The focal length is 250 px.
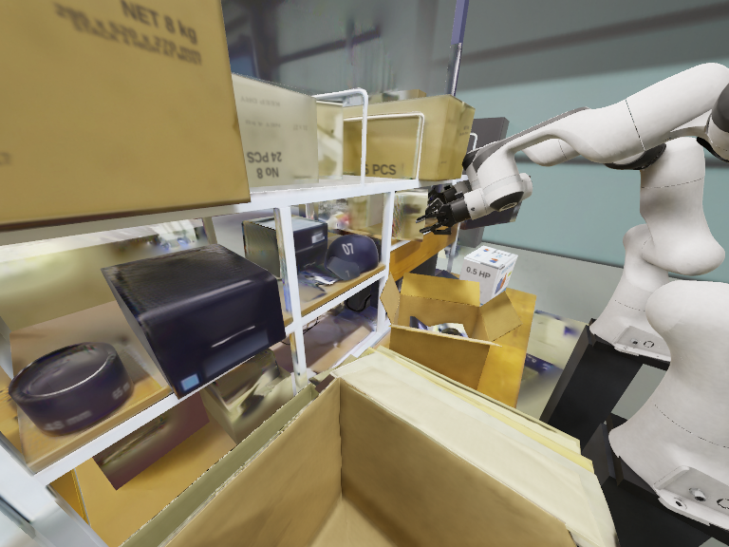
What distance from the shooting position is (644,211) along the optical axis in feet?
2.333

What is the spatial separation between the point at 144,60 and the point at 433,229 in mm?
776

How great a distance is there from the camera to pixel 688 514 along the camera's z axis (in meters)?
0.423

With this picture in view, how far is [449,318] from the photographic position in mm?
1003

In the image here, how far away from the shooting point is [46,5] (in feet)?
0.647

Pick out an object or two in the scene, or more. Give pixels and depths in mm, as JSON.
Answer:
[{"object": "dark tape roll", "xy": [68, 394], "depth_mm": 326}, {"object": "black printer", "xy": [187, 292], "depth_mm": 400}, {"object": "brown cardboard box", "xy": [441, 298], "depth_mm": 985}]

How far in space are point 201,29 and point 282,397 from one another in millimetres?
811

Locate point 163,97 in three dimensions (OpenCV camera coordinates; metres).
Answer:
(-0.220, -0.193, 0.269)

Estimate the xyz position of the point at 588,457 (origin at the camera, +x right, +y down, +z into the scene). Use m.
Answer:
(0.551, 0.451, 0.603)

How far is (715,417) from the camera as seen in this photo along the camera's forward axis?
1.282 ft

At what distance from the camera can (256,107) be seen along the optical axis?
54.3cm

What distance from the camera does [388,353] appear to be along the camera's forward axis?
66.6 centimetres

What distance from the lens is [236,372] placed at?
0.633m

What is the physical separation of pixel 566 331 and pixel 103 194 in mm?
1917

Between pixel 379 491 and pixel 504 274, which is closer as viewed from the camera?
pixel 379 491

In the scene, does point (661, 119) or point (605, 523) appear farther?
point (661, 119)

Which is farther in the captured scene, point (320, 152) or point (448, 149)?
point (448, 149)

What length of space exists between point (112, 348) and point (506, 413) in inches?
28.70
